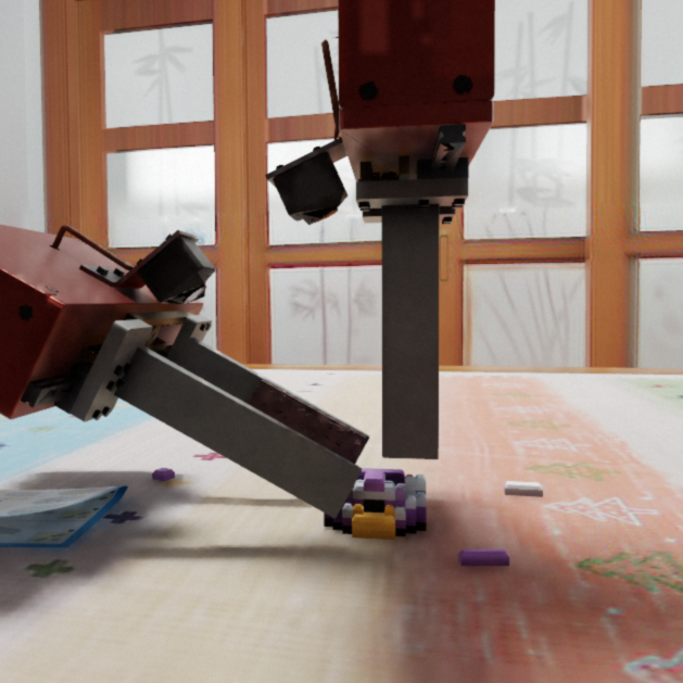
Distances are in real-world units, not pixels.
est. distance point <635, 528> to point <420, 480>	3.4in
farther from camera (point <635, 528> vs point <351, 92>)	Point <635, 528>
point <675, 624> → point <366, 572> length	3.5in
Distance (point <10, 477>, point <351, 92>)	10.7in
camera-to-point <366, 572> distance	9.5in
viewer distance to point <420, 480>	11.2in
